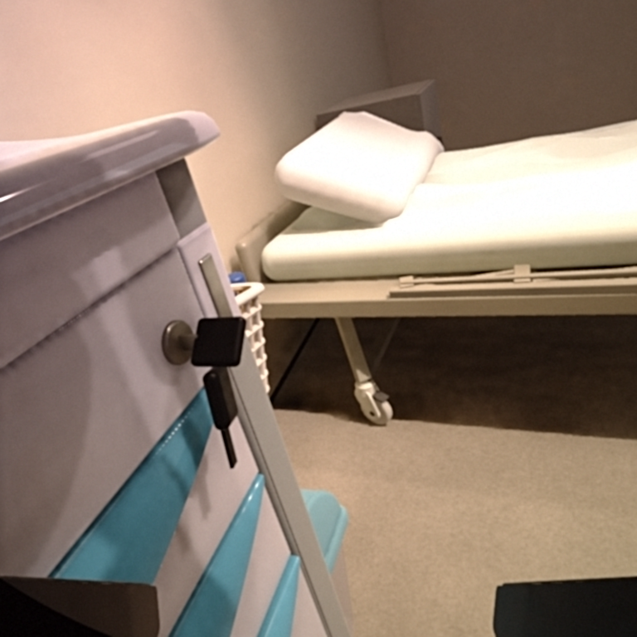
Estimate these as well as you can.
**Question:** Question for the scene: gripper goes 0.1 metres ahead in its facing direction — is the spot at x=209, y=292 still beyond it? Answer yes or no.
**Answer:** yes

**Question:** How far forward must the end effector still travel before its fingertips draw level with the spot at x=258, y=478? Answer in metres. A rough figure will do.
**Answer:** 0.18

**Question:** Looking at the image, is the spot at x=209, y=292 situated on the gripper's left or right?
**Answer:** left

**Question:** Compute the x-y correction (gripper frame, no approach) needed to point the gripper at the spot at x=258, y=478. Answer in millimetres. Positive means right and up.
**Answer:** -39, -79

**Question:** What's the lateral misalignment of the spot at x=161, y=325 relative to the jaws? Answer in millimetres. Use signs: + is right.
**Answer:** -74

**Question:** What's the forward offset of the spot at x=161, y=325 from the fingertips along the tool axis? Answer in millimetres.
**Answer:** 129

